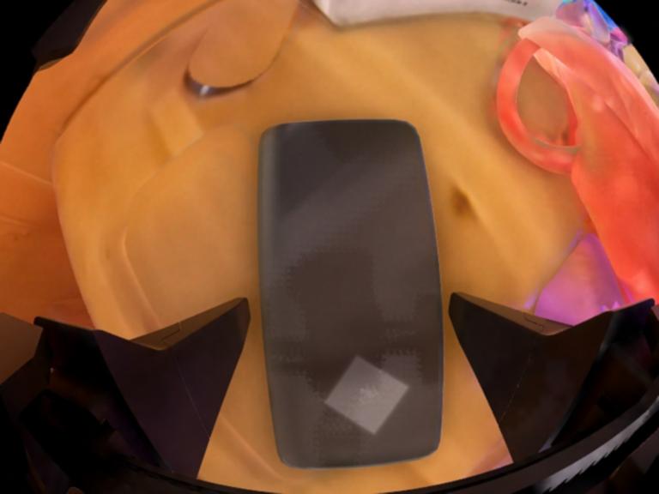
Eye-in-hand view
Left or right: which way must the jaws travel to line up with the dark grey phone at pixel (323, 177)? left
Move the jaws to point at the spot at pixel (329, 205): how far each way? left 0.9 centimetres / up 4.0 centimetres
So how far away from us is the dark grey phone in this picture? 11.2 centimetres
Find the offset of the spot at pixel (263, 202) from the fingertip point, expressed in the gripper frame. left 3.6 centimetres / up 4.1 centimetres / forward 1.4 centimetres
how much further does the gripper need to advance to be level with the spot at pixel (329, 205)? 1.3 centimetres
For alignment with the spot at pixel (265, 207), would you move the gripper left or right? left
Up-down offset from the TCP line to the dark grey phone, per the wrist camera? up 5.2 centimetres
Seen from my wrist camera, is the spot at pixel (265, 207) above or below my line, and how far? up 4.0 centimetres
